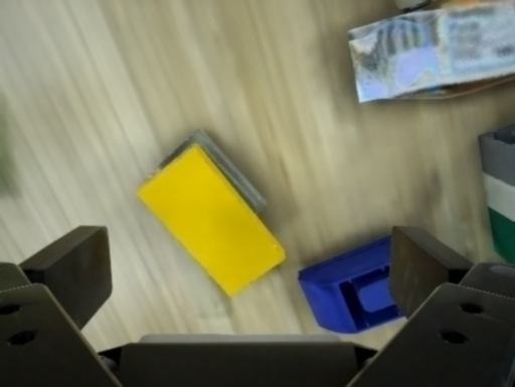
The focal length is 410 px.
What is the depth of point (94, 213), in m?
0.202
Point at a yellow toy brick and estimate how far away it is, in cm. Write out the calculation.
Position in the image: (195, 215)
Edges: (166, 167), (256, 278)
Size in the image = sqrt((256 - 166)**2 + (278 - 167)**2) = 143 px
True size ~ 6.3 cm
Distance from the camera = focal length * true size / size in the image = 410 * 6.3 / 143 = 18.1 cm
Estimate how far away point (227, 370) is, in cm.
5.0
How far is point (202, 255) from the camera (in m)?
0.179
